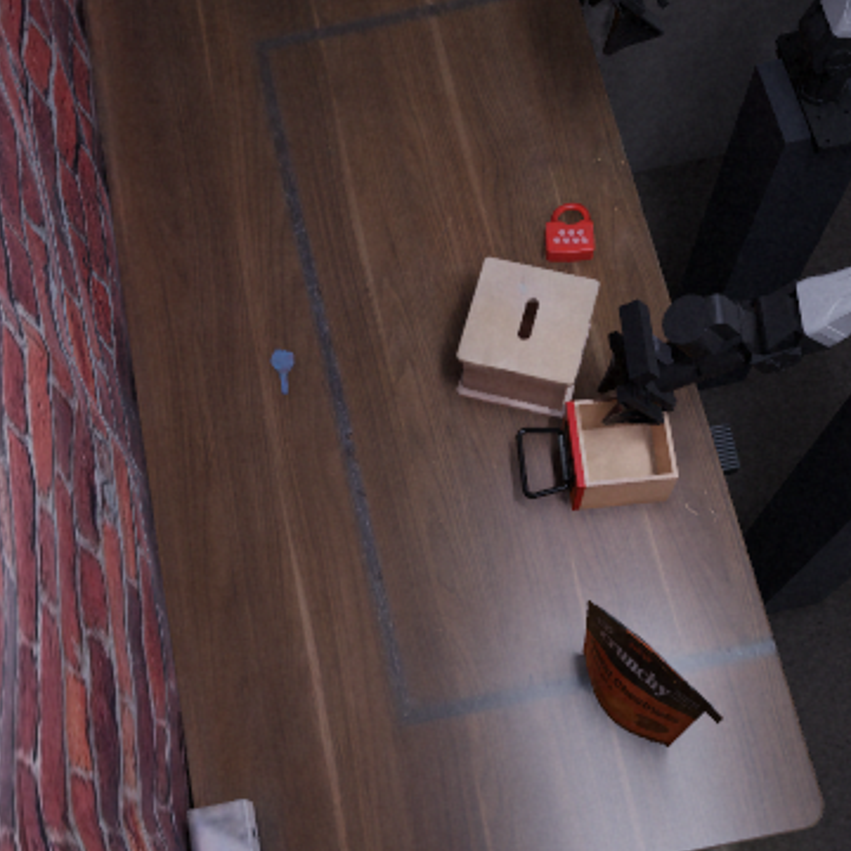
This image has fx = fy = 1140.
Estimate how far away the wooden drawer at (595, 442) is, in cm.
144.3
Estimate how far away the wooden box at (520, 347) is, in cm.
146.7
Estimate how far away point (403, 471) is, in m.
1.501
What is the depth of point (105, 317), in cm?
150.8
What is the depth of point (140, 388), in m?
1.561
